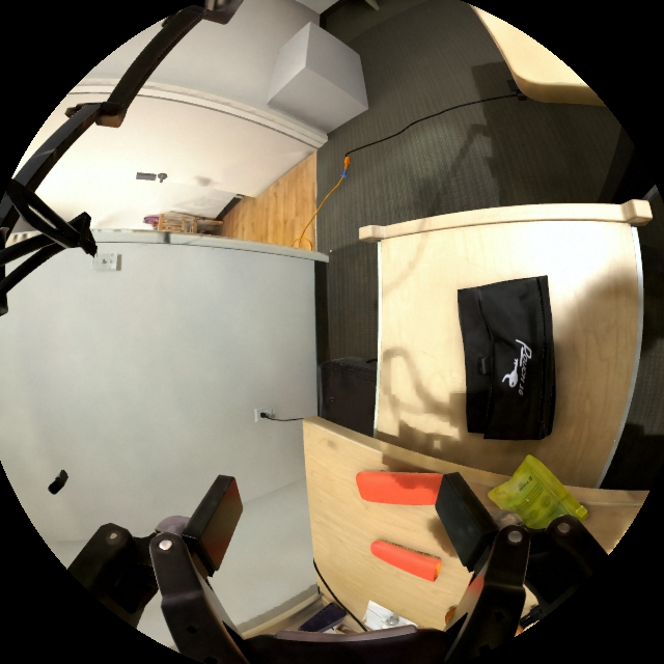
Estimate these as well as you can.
Query: Identify the one closer to the camera: the black pouch @ (510, 392) or the coral-red case @ (392, 487).
Result: The black pouch.
Query: Range to the surface at (234, 274)? No need to be exact.
Result: ~102 centimeters.
Query: Hey, which is nearer the camera, the surface at (144, 346) or the surface at (306, 224)?
Result: The surface at (144, 346).
Query: What depth would a depth sensor at the camera report for the surface at (351, 379)? No need to be exact.
Result: ~103 centimeters.
Query: Distance from camera: which is greater, the surface at (528, 475) or the surface at (319, 101)?
Result: The surface at (319, 101).
Query: Let me know the depth of the surface at (394, 362). No need to be exact.
Result: ~33 centimeters.
